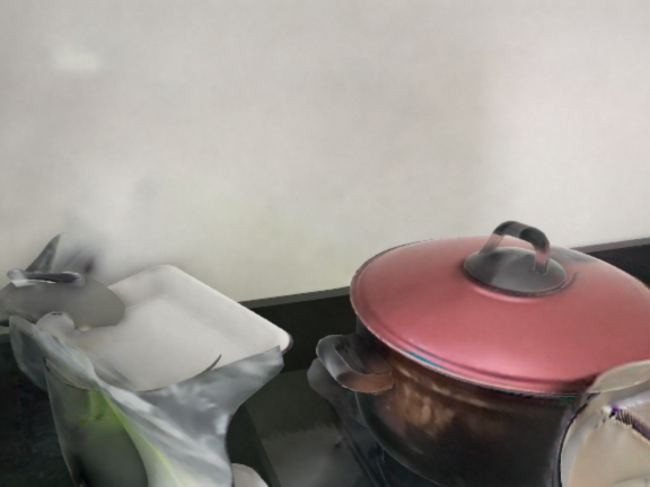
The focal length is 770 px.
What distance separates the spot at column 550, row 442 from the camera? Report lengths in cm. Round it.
51 cm
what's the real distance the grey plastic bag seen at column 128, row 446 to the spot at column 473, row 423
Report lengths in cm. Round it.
25 cm
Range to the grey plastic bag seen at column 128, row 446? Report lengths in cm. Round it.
56 cm
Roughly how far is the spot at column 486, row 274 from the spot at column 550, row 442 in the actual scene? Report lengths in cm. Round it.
12 cm
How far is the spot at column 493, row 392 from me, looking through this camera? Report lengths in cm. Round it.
49 cm
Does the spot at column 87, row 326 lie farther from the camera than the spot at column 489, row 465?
yes
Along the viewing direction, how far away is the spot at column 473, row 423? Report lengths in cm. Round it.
51 cm
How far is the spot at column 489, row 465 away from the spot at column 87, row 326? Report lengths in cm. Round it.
33 cm
